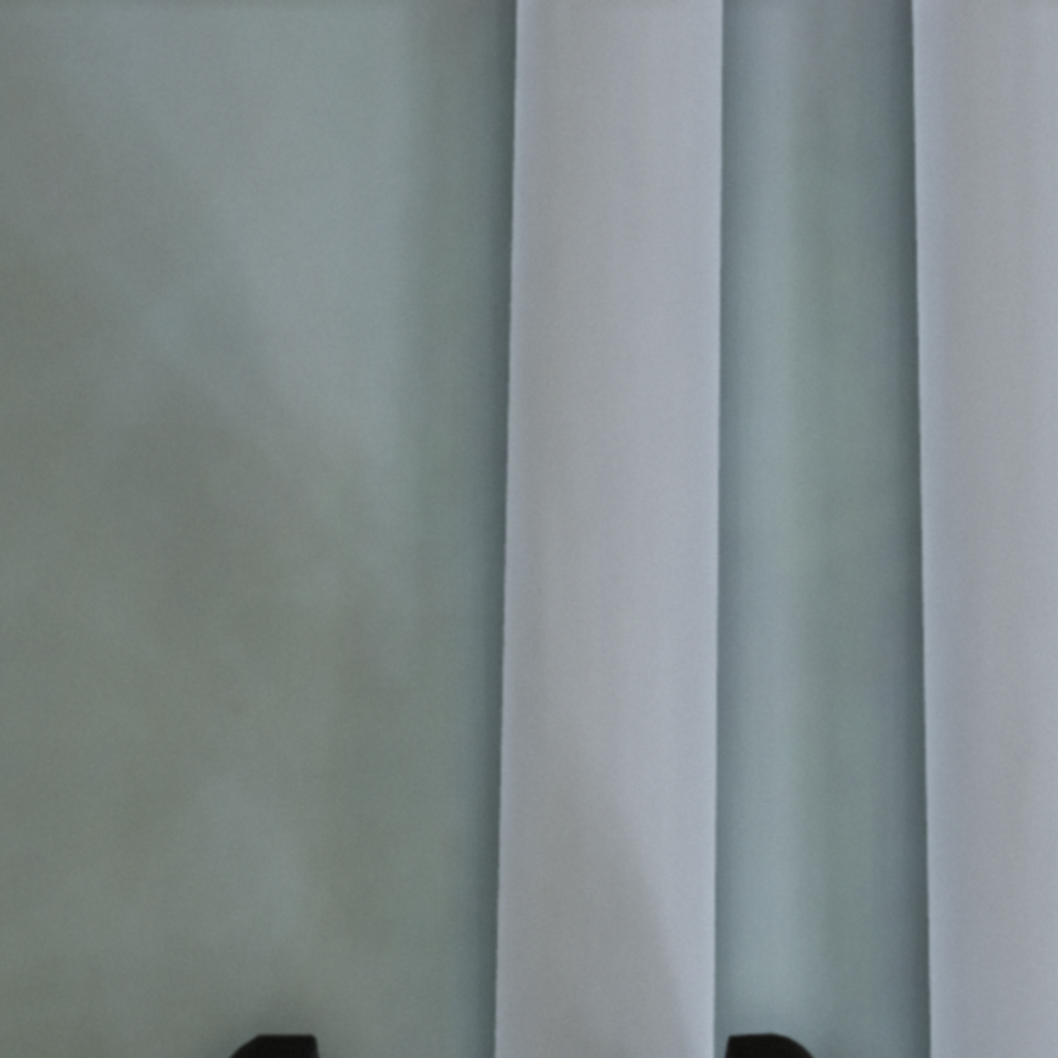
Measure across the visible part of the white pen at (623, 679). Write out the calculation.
Real size: about 1.0 cm
Endpoints: (502, 678), (716, 680)
Apparent size = sqrt((716 - 502)^2 + (680 - 678)^2) = 214 px
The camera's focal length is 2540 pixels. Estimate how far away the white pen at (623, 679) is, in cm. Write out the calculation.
Distance from the camera = focal length * real size / apparent size = 2540 * 1.0 / 214 = 11.9 cm
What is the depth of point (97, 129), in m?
0.14
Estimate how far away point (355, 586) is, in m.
0.13
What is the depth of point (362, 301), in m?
0.13
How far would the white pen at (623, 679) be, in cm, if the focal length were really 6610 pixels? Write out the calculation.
Distance from the camera = focal length * real size / apparent size = 6610 * 1.0 / 214 = 30.9 cm
